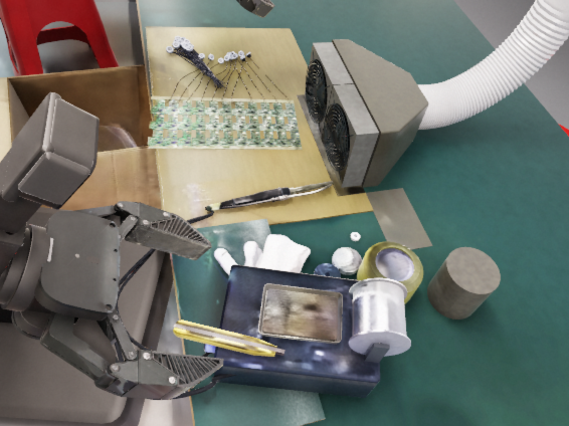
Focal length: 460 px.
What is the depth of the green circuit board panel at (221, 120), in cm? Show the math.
Actual span: about 26.6 cm
Opposite edges: (154, 120), (297, 122)
Span in pixels = sqrt((297 - 154)^2 + (122 - 120)^2) = 143 px
Distance = focal length * actual span / span in pixels = 460 * 26.6 / 143 = 85.6 cm
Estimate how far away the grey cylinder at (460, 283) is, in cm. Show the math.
Actual span: about 10.9 cm
Opposite edges: (436, 309), (488, 255)
Span in pixels = sqrt((488 - 436)^2 + (309 - 255)^2) = 75 px
Distance = focal length * actual span / span in pixels = 460 * 10.9 / 75 = 66.9 cm
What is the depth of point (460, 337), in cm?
66.8
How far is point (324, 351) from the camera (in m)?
0.54
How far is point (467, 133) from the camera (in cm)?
94.8
